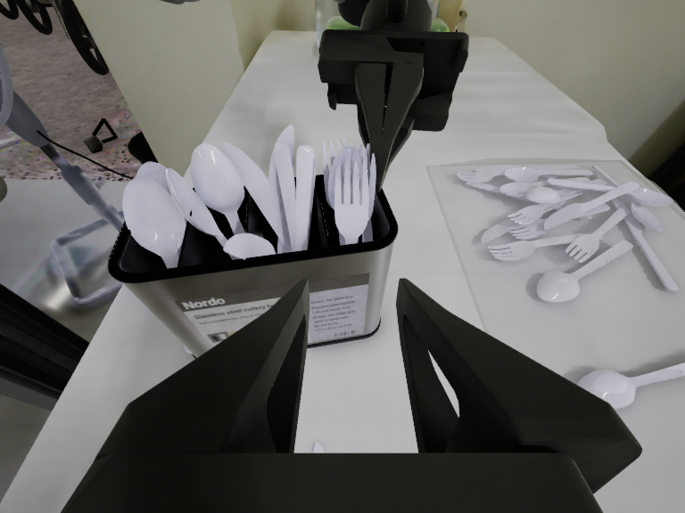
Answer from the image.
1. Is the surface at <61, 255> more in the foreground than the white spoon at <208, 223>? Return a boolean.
false
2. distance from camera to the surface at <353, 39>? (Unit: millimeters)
206 millimeters
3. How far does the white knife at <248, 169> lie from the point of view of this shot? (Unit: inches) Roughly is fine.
9 inches
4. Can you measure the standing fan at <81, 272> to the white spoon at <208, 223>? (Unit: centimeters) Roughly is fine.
138 centimeters
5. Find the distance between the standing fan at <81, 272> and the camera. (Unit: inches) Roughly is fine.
48 inches
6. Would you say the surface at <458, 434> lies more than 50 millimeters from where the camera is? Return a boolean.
true
